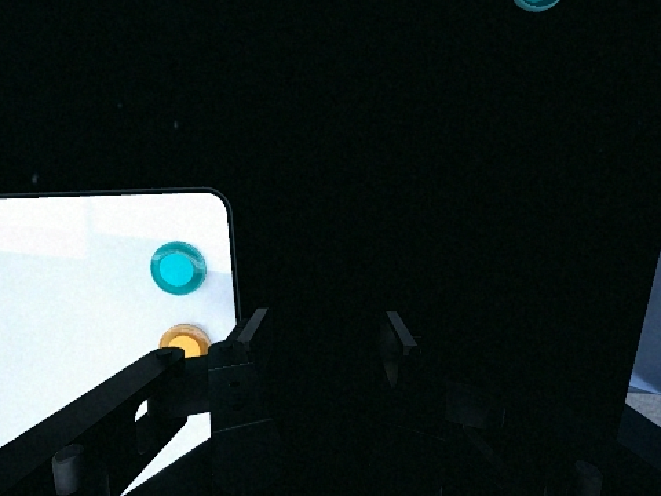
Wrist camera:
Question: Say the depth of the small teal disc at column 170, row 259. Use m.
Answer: roughly 0.166 m

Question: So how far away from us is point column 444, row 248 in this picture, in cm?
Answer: roughly 17.9 cm

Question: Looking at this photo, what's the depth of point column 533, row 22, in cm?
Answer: roughly 16.1 cm

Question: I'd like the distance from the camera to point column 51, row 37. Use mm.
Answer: roughly 159 mm

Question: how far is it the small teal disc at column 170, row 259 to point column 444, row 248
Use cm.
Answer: roughly 15.1 cm

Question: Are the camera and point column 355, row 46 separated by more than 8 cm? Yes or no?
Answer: yes

